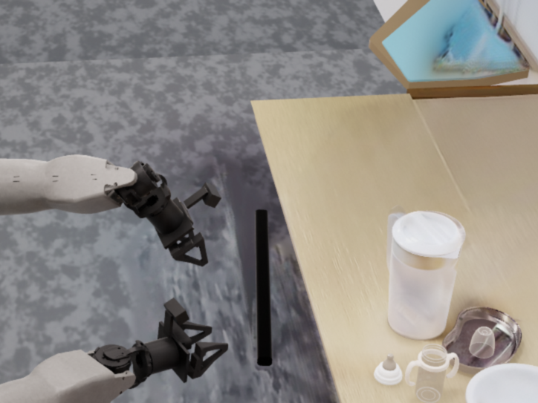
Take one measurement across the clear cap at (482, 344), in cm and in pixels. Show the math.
Real span ≈ 5.9 cm
Endpoints: (479, 357), (488, 327)
Span in pixels = √((488 − 479)² + (357 − 327)²) = 31 px
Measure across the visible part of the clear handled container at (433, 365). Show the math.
Real span ≈ 10.2 cm
Endpoints: (416, 394), (445, 348)
Span in pixels = √((445 − 416)² + (394 − 348)²) = 54 px
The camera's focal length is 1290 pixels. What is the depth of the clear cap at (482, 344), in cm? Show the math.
Distance = focal length × real span ÷ span in pixels = 1290 × 5.9 ÷ 31 = 245.5 cm
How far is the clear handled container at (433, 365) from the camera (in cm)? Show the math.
Distance = focal length × real span ÷ span in pixels = 1290 × 10.2 ÷ 54 = 243.7 cm
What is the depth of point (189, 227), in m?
2.369
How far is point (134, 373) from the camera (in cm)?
230.0
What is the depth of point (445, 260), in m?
2.342
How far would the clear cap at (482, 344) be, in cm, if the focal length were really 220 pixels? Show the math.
Distance = focal length × real span ÷ span in pixels = 220 × 5.9 ÷ 31 = 41.9 cm
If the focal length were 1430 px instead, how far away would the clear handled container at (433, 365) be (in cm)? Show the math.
Distance = focal length × real span ÷ span in pixels = 1430 × 10.2 ÷ 54 = 270.1 cm
